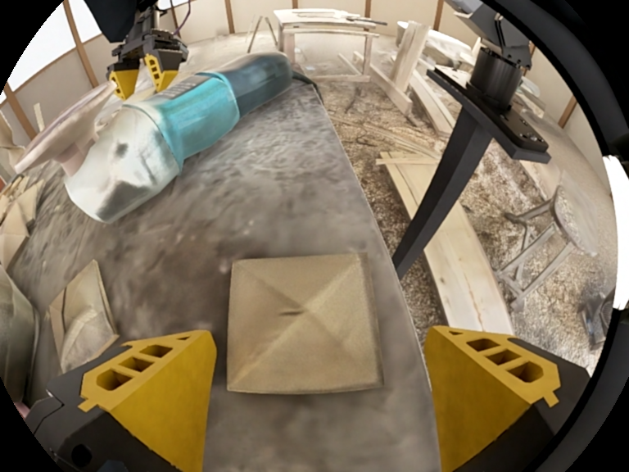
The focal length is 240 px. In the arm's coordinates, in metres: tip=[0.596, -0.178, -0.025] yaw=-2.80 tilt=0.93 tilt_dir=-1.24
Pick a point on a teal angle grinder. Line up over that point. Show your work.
Teal angle grinder: pixel (201, 114)
Going straight down, the gripper lands at: (319, 344)
Error right in the image ≈ -0.085 m
Error up in the image ≈ 0.144 m
Image right, in the arm's axes = (cos(yaw), sin(yaw)) = (cos(-2.80), sin(-2.80)) = (-0.942, -0.335)
Image up, in the arm's axes = (-sin(yaw), cos(yaw)) = (0.335, -0.942)
Move = error right × image right + error up × image up = -0.085 × (-0.942, -0.335) + 0.144 × (0.335, -0.942) = (0.128, -0.107) m
Goal = tip + move = (0.596, -0.178) + (0.128, -0.107) = (0.724, -0.285) m
Length of the move = √(0.128² + (-0.107)²) = 0.167 m
Lined up already (within 0.02 m)? 0.167 ≥ 0.02, so no
